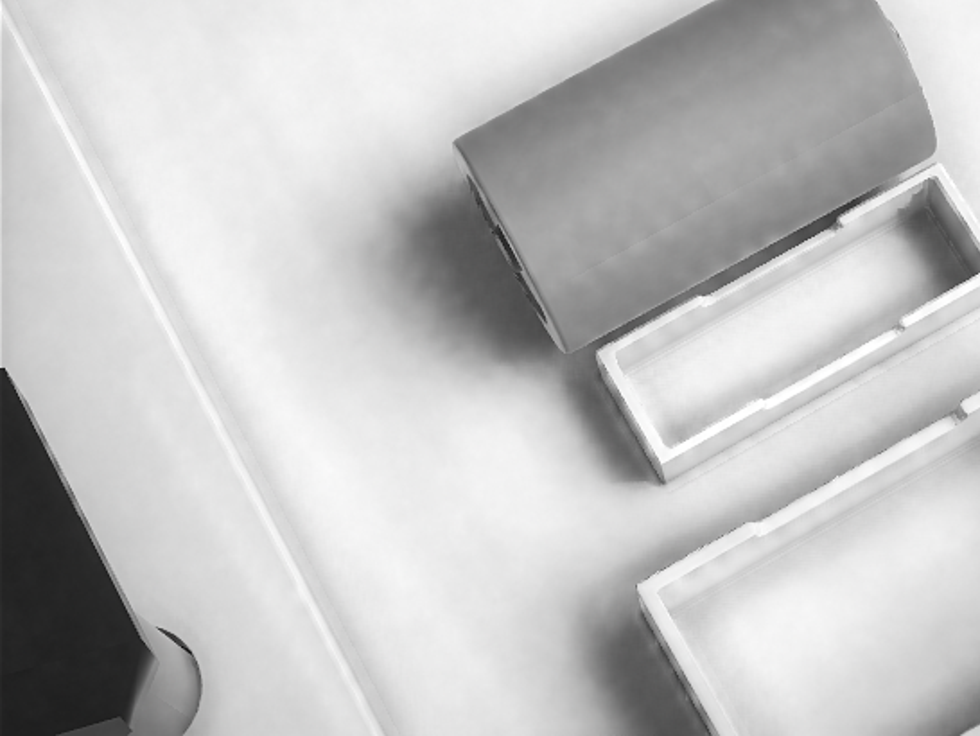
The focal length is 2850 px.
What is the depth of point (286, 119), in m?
0.411
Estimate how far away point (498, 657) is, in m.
0.383
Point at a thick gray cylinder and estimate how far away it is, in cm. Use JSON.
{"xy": [616, 135], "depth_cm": 37.1}
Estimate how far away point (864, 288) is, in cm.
39.5
